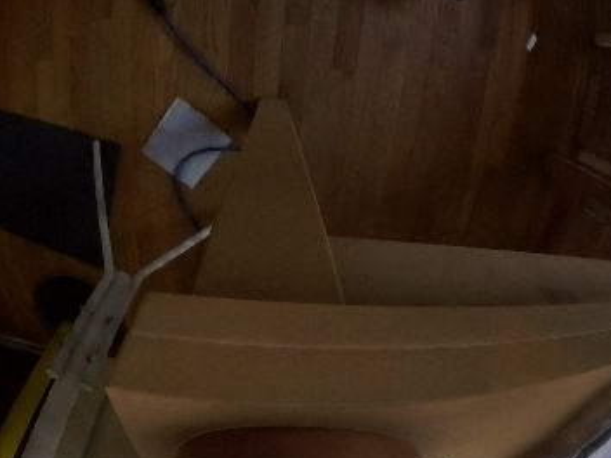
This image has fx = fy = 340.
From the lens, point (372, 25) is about 66.1cm away.
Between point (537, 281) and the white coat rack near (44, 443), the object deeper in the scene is the white coat rack near (44, 443).
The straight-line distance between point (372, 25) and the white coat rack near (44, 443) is 94.0cm.
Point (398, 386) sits 7.2cm from the camera.
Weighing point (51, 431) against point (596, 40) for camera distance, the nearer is point (51, 431).
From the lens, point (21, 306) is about 93.4cm away.
